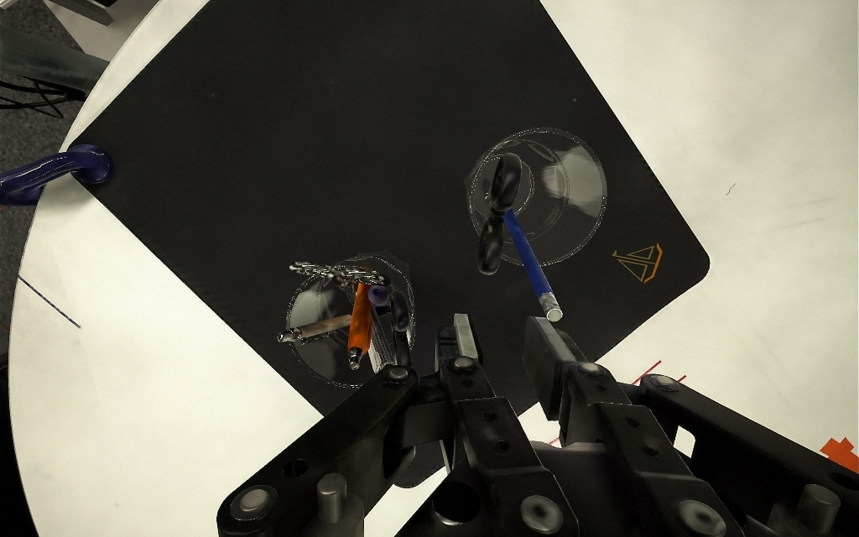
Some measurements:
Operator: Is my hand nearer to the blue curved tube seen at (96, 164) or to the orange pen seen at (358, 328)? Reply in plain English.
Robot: Nearer: the orange pen
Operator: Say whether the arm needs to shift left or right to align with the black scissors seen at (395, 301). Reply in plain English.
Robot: Left, that's it.
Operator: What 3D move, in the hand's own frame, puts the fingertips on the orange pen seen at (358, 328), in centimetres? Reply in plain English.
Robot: The TCP reaches the orange pen seen at (358, 328) after a tool-frame translation of 7.0 centimeters to the left, 3.4 centimeters down and 8.2 centimeters forward.
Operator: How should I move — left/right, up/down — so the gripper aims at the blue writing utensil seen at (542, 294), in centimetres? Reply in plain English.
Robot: Needs 2.8 centimeters to the right and 0.4 centimeters up to point at the blue writing utensil seen at (542, 294).
